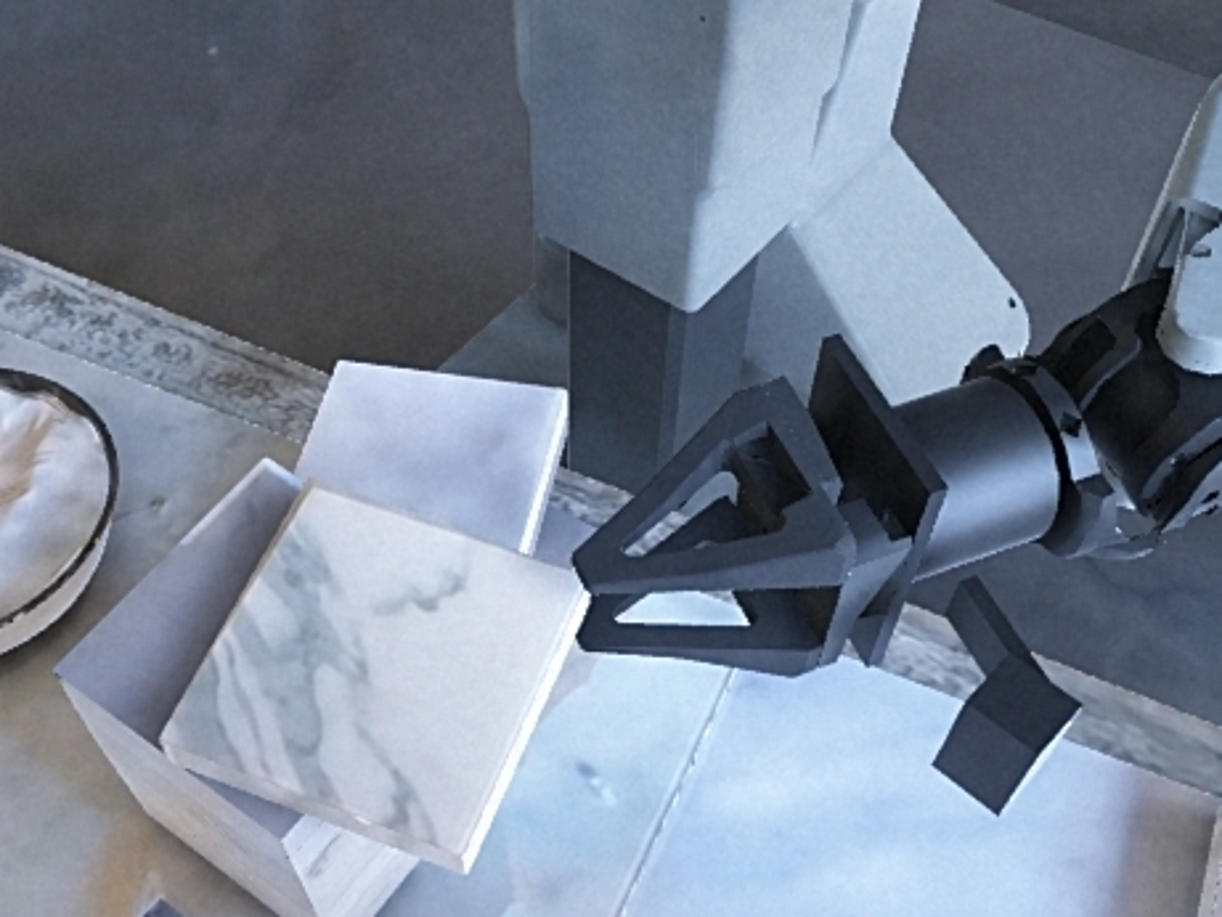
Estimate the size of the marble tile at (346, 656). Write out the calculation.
Physical size ≈ 10.3 cm
Opposite edges: (230, 612), (532, 728)
Size in pixels = √((532 - 230)² + (728 - 612)²) = 324 px
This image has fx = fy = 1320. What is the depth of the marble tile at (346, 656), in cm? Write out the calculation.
Distance from the camera = focal length × physical size / size in pixels = 1320 × 10.3 / 324 = 42.0 cm
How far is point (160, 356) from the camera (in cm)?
67.3
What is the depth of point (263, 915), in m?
0.492
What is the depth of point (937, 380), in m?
1.210
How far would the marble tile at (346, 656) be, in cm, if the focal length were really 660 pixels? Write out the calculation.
Distance from the camera = focal length × physical size / size in pixels = 660 × 10.3 / 324 = 21.0 cm
